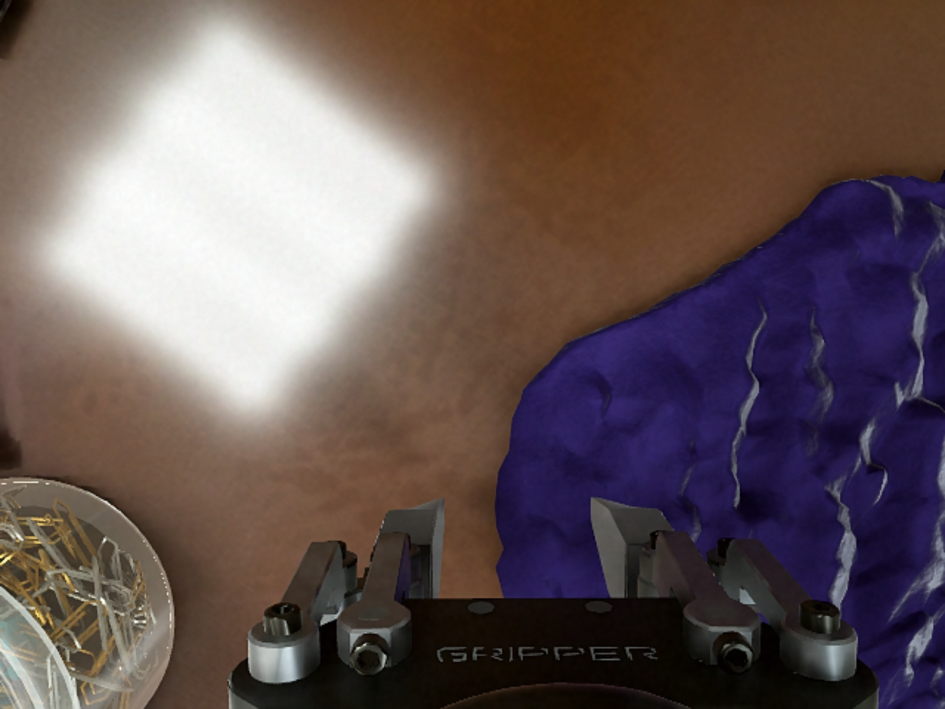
Distance-wise, which is closer to the fingertips: the surface at (607, 90) or the surface at (12, 454)?
A. the surface at (607, 90)
B. the surface at (12, 454)

A

If the gripper were to line up with the surface at (223, 138), would it shift left or right?
A. left
B. right

A

Give the along-axis distance from the fingertip plane to the surface at (223, 138). [cm]

1.9 centimetres

